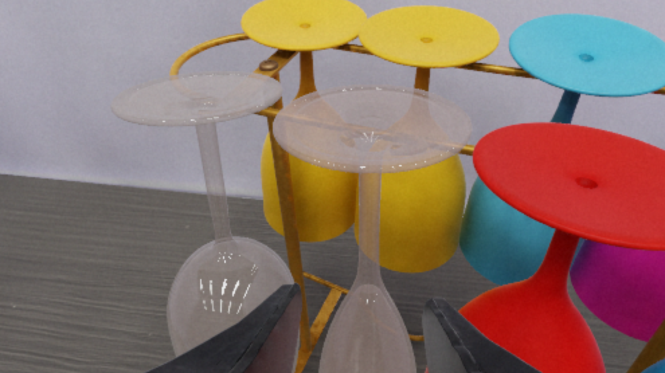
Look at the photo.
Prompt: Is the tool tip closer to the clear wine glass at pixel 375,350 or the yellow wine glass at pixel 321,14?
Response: The clear wine glass.

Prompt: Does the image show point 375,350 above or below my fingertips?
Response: Below.

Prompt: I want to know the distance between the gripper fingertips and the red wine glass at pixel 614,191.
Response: 88mm.

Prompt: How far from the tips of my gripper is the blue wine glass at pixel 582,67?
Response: 159mm.

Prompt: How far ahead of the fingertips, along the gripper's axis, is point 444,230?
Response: 121mm.

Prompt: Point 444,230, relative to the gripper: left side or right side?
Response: Right.

